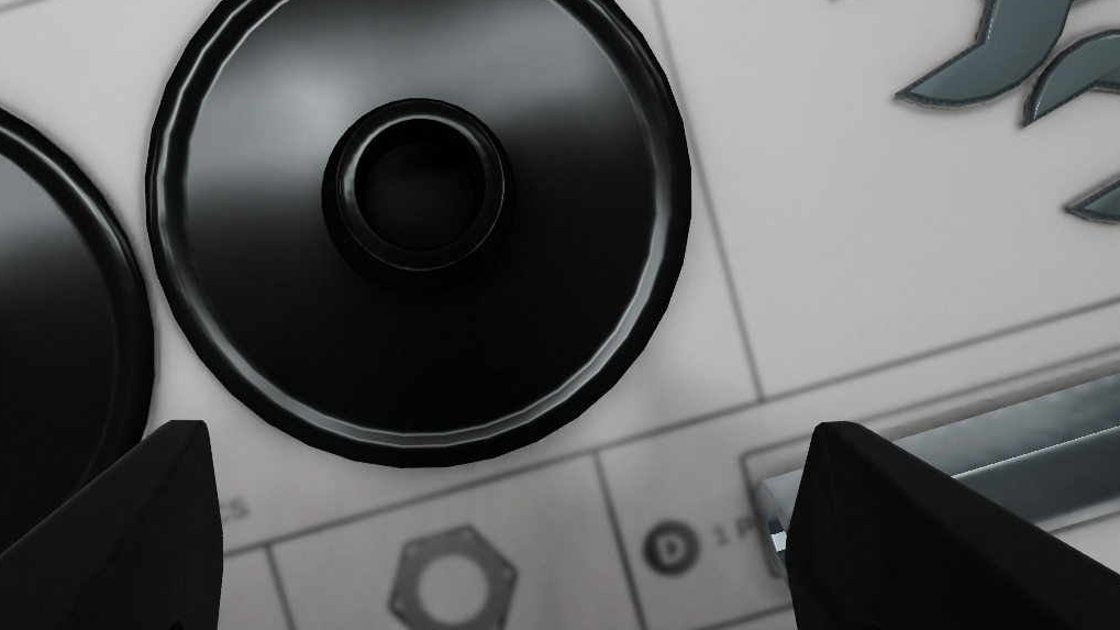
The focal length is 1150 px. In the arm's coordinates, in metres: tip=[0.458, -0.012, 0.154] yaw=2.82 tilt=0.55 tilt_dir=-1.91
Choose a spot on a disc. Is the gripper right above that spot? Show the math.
Disc: pixel (354, 111)
Spot straight below the gripper: (465, 388)
Gap right in the picture ≈ -0.016 m
Gap up in the picture ≈ 0.038 m
Picture right, in the arm's axes = (cos(yaw), sin(yaw)) = (cos(2.82), sin(2.82)) = (-0.949, 0.316)
Picture up, in the arm's axes = (-sin(yaw), cos(yaw)) = (-0.316, -0.949)
Move = gap right × picture right + gap up × picture up = -0.016 × (-0.949, 0.316) + 0.038 × (-0.316, -0.949) = (0.003, -0.041) m
Target = tip + move = (0.458, -0.012) + (0.003, -0.041) = (0.461, -0.053) m
Distance to move = √(0.003² + (-0.041)²) = 0.041 m
Lined up (within 0.02 m)? 0.041 ≥ 0.02, so no
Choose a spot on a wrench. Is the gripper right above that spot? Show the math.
Wrench: pixel (1064, 85)
Spot straight below the gripper: (465, 388)
Gap right in the picture ≈ 0.083 m
Gap up in the picture ≈ 0.042 m
Picture right, in the arm's axes = (cos(yaw), sin(yaw)) = (cos(2.82), sin(2.82)) = (-0.949, 0.316)
Picture up, in the arm's axes = (-sin(yaw), cos(yaw)) = (-0.316, -0.949)
Move = gap right × picture right + gap up × picture up = 0.083 × (-0.949, 0.316) + 0.042 × (-0.316, -0.949) = (-0.092, -0.014) m
Target = tip + move = (0.458, -0.012) + (-0.092, -0.014) = (0.366, -0.026) m
Distance to move = √((-0.092)² + (-0.014)²) = 0.093 m
Lined up (within 0.02 m)? 0.093 ≥ 0.02, so no
